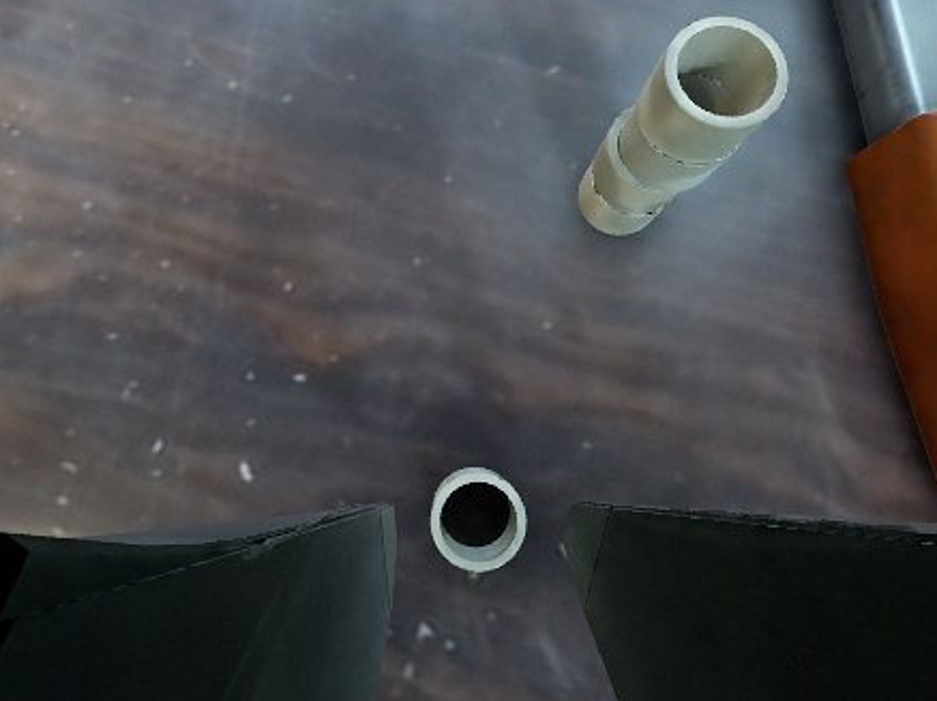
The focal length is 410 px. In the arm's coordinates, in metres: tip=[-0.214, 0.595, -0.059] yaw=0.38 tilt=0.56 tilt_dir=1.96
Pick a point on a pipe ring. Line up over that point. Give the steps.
Pipe ring: pixel (472, 554)
Spot straight below the gripper: (473, 478)
Gap right in the picture ~ -0.001 m
Gap up in the picture ~ -0.017 m
Picture right, in the arm's axes = (cos(yaw), sin(yaw)) = (cos(0.38), sin(0.38)) = (0.929, 0.371)
Picture up, in the arm's axes = (-sin(yaw), cos(yaw)) = (-0.371, 0.929)
Move = gap right * picture right + gap up * picture up = -0.001 * (0.929, 0.371) + (-0.017) * (-0.371, 0.929) = (0.005, -0.016) m
Goal = tip + move = (-0.214, 0.595) + (0.005, -0.016) = (-0.209, 0.579) m
Length of the move = sqrt(0.005**2 + (-0.016)**2) = 0.017 m
Lined up already (within 0.02 m)? 0.017 < 0.02, so yes
